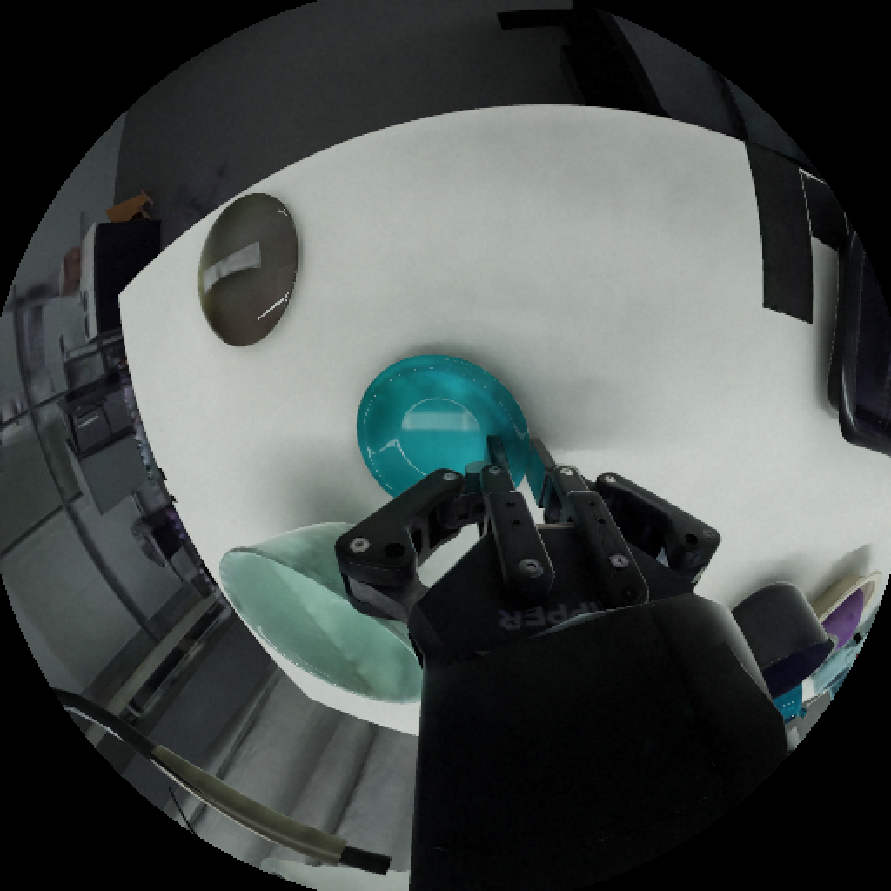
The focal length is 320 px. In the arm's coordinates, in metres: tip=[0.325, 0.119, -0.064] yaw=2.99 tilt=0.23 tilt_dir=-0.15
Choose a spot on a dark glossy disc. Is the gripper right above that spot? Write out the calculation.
Dark glossy disc: pixel (265, 235)
Going straight down, the gripper lands at: (512, 446)
Error right in the image ~ -0.155 m
Error up in the image ~ 0.129 m
Image right, in the arm's axes = (cos(yaw), sin(yaw)) = (cos(2.99), sin(2.99)) = (-0.989, 0.151)
Image up, in the arm's axes = (-sin(yaw), cos(yaw)) = (-0.151, -0.989)
Move = error right * image right + error up * image up = -0.155 * (-0.989, 0.151) + 0.129 * (-0.151, -0.989) = (0.134, -0.151) m
Target = tip + move = (0.325, 0.119) + (0.134, -0.151) = (0.459, -0.032) m
Length of the move = sqrt(0.134**2 + (-0.151)**2) = 0.202 m
Lined up (within 0.02 m)? 0.202 >= 0.02, so no
